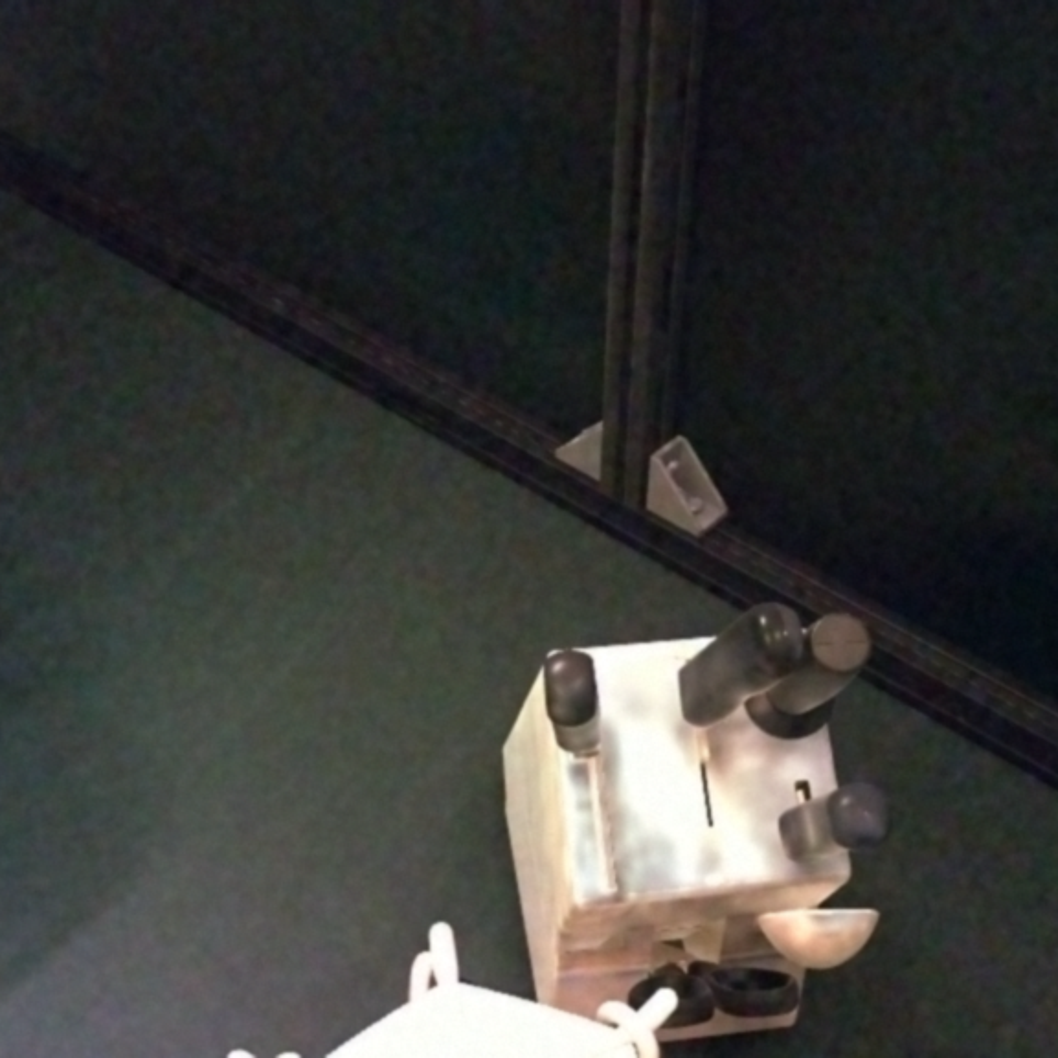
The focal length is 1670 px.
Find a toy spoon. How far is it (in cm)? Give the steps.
Pixel: (845, 930)
Edges: (768, 938), (868, 938)
Size in the image = 868 - 768 = 100 px
Physical size ≈ 2.5 cm
Distance = focal length · physical size / size in the image = 1670 · 2.5 / 100 = 41.8 cm
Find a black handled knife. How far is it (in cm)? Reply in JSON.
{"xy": [581, 709], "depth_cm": 35.0}
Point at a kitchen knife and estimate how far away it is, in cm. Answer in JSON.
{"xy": [772, 651], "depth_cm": 36.6}
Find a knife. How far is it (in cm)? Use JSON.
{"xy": [860, 810], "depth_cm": 36.2}
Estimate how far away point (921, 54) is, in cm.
49.3
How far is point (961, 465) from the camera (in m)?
0.560
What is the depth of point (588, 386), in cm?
66.5
